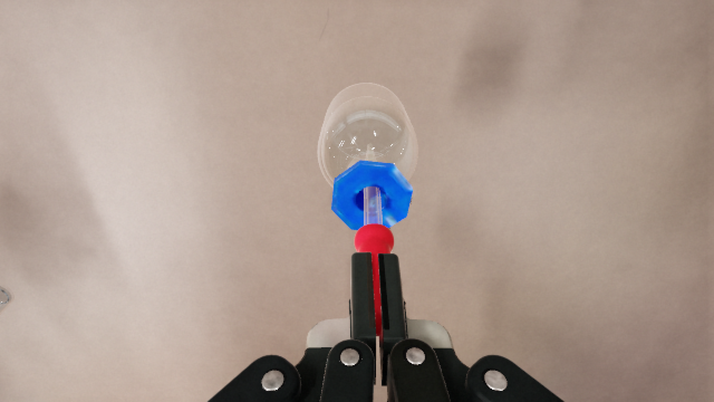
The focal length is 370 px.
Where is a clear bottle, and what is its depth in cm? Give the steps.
Pixel: (383, 160)
Edge pixels: (318, 156), (418, 156)
Apparent size = 418 - 318 = 100 px
Physical size: about 5.4 cm
Distance from the camera = focal length * physical size / apparent size = 370 * 5.4 / 100 = 20.0 cm
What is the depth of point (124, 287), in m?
0.340
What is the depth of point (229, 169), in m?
0.275
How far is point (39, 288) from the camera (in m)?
0.340
